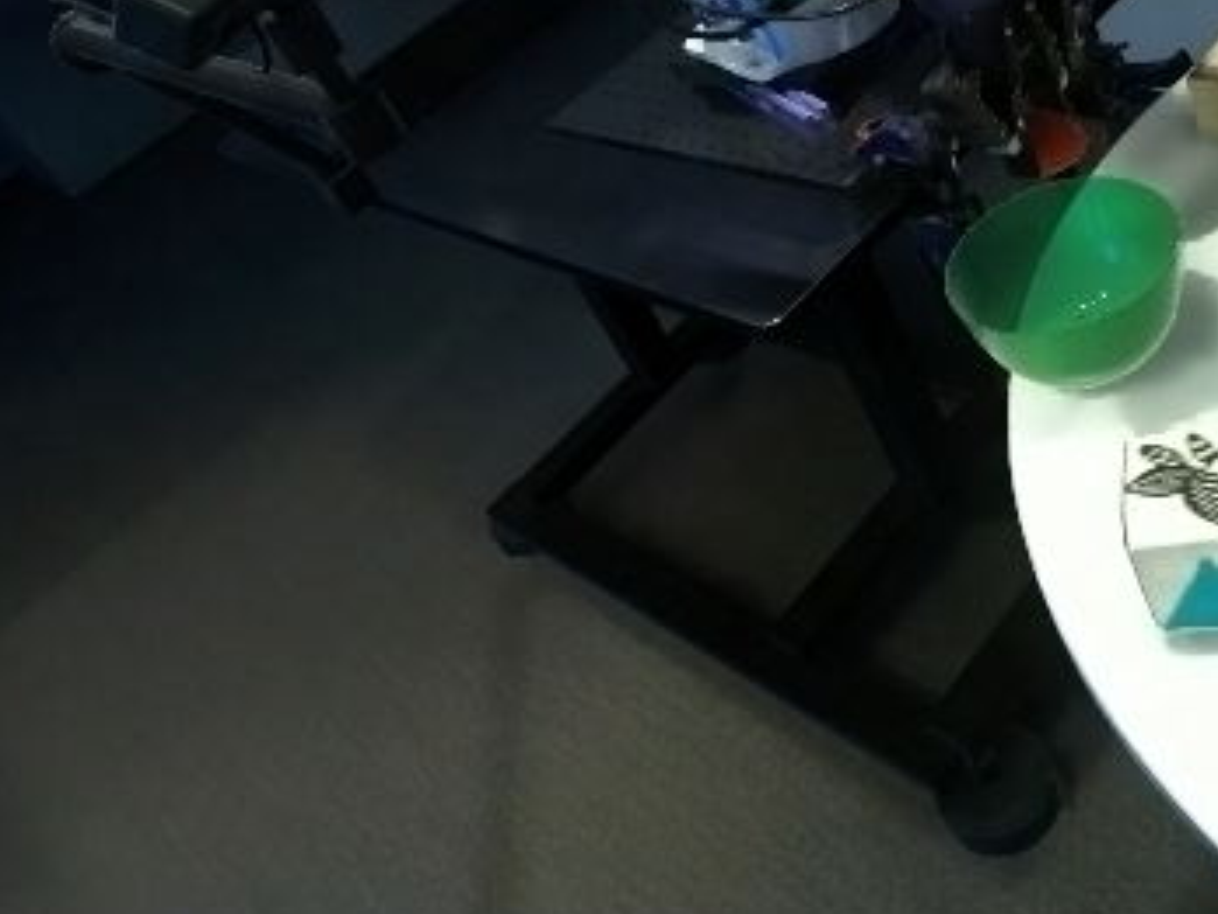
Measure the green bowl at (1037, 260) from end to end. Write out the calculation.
Physical size: about 15.2 cm
Edge pixels: (945, 281), (1179, 281)
Size in pixels = 1179 - 945 = 234 px
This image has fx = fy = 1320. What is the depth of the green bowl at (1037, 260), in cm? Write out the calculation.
Depth = focal length * physical size / size in pixels = 1320 * 15.2 / 234 = 85.7 cm
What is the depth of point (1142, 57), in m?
2.353
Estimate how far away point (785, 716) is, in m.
1.671
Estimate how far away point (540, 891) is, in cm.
160.8
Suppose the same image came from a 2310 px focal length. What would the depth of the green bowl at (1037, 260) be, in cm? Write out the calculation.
Depth = focal length * physical size / size in pixels = 2310 * 15.2 / 234 = 150.1 cm
